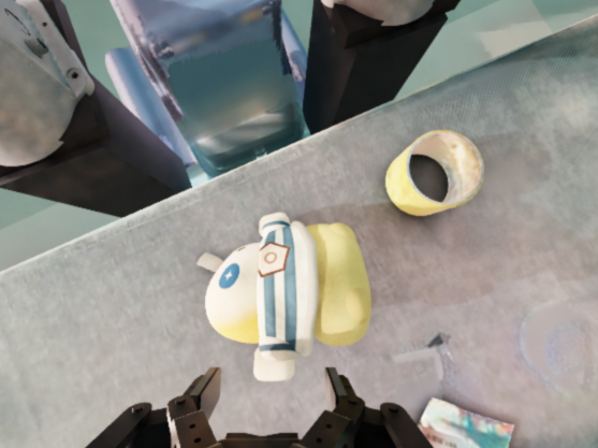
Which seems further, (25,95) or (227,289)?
(25,95)

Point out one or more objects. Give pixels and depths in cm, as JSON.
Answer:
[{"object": "yellow tape roll", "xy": [455, 153], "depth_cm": 28.5}]

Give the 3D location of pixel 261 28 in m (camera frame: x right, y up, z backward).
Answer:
(-0.055, 0.274, -0.343)

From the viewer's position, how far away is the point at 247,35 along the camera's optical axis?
342 mm

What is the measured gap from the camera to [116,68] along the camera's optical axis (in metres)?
0.671

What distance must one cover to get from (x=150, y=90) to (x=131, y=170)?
18.72 inches

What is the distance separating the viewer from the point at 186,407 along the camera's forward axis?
4.26 inches

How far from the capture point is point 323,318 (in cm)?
17.0

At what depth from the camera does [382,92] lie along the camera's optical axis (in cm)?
46.9

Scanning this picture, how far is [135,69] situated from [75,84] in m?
0.545

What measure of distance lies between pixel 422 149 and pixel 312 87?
13.03 inches

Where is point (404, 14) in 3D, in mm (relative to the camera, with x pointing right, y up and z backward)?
(131, 261, -314)

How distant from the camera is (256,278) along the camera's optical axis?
0.191 meters

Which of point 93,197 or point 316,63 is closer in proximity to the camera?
point 93,197

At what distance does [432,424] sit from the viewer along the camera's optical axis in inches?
10.00

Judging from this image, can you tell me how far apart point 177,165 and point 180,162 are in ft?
0.150

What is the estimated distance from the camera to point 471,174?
0.273 meters

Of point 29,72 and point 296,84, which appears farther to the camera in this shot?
point 296,84
